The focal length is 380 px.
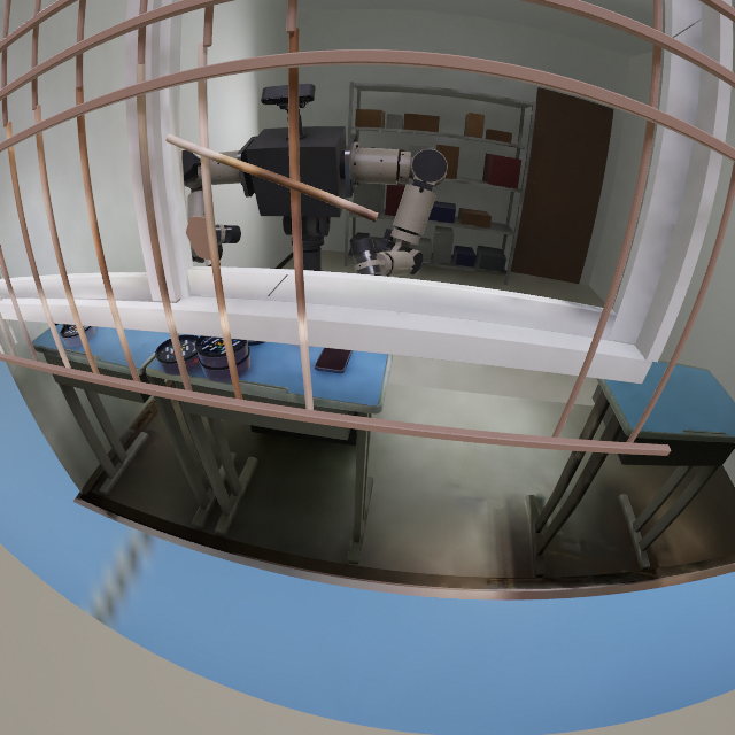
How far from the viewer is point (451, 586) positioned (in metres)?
1.120

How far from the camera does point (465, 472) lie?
157.7 cm

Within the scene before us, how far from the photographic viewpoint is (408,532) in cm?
132.6

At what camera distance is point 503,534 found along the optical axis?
1.309 meters

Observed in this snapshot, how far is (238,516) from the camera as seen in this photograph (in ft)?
4.382

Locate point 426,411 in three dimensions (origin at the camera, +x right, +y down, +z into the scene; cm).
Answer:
(30.4, 22.7, 190.7)

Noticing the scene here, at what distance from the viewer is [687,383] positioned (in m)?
0.910

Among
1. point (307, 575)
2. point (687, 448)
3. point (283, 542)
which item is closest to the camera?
point (687, 448)

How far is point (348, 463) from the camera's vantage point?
160.3 cm

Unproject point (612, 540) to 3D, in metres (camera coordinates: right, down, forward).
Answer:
(1.037, 0.731, 1.238)

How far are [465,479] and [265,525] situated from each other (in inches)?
33.61

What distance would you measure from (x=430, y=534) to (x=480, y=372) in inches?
46.13

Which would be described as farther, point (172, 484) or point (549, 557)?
point (172, 484)

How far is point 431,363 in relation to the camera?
2274 mm

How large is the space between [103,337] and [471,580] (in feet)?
4.816

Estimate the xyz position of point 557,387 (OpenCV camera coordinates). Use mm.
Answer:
(1174, 124, 2119)

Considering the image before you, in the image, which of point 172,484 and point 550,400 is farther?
point 550,400

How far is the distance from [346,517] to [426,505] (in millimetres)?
325

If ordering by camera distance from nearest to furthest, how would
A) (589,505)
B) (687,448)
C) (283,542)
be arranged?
(687,448)
(283,542)
(589,505)

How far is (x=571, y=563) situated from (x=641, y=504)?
555 mm

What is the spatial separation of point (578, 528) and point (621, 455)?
65.9 cm

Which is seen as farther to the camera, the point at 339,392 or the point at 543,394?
the point at 543,394

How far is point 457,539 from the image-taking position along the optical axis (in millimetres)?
1299
